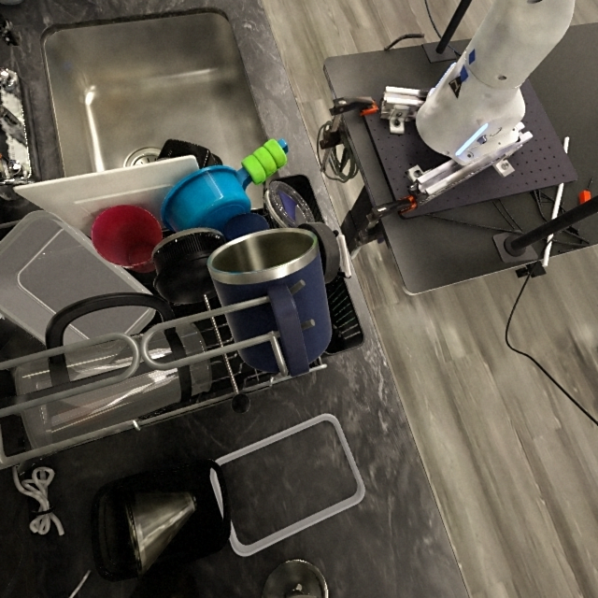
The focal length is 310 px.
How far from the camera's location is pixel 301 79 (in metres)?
1.765

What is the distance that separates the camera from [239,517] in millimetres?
478

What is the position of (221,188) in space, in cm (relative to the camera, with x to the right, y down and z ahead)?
(-9.2, -13.2, 36.8)

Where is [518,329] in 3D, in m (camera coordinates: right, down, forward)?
(1.092, 0.151, 1.541)

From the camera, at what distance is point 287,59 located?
178.9cm

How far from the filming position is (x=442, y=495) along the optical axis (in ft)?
4.362

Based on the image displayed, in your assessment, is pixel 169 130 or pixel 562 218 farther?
pixel 169 130

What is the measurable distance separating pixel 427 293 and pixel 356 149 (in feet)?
3.406

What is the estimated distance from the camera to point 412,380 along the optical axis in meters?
1.431

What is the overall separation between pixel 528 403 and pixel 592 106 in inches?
48.65

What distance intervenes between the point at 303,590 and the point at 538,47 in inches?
33.73

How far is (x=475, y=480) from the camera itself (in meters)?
1.356

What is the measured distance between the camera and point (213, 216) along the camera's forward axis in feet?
1.238

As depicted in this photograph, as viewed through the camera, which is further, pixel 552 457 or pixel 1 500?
pixel 552 457

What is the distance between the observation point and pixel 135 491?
42.5cm

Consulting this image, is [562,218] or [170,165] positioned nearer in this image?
[170,165]

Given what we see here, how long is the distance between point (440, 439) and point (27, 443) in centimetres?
148.8
